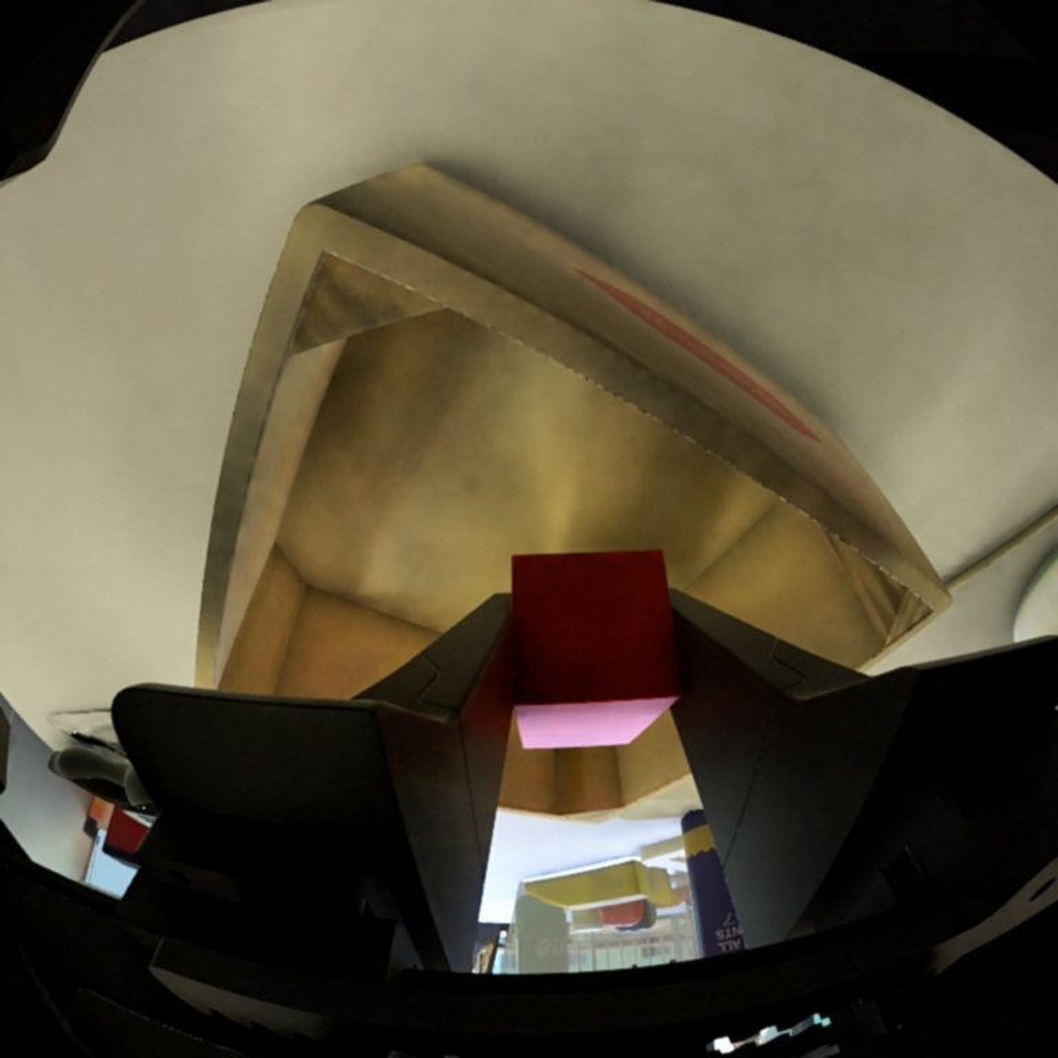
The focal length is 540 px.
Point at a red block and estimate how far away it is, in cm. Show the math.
Position in the image: (586, 616)
Edges: (512, 651), (676, 646)
Size in the image = √((676 − 512)² + (651 − 646)²) = 164 px
Real size ≈ 2.9 cm
Distance = focal length × real size ÷ size in the image = 540 × 2.9 ÷ 164 = 9.5 cm
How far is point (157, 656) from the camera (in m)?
0.203
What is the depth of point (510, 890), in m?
0.546
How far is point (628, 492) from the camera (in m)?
0.142
